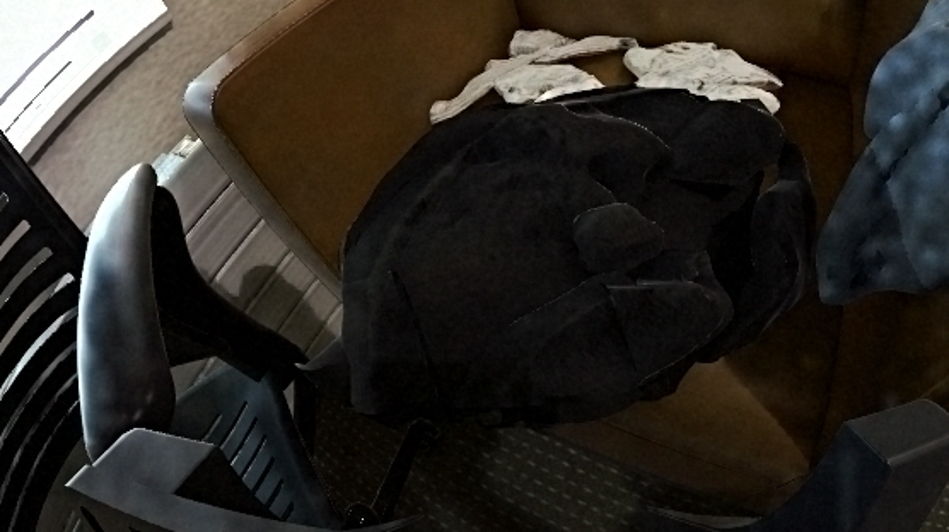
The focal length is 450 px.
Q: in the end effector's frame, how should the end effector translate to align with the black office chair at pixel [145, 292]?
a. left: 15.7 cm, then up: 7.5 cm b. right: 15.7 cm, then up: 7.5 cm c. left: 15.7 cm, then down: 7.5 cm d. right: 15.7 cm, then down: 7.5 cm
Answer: a. left: 15.7 cm, then up: 7.5 cm
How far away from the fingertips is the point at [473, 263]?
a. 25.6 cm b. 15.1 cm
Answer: b. 15.1 cm
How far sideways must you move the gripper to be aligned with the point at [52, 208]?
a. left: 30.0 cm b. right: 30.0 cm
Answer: a. left: 30.0 cm
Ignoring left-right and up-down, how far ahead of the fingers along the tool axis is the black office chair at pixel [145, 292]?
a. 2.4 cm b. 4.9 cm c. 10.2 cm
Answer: a. 2.4 cm
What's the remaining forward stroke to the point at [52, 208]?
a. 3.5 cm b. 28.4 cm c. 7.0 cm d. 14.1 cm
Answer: c. 7.0 cm
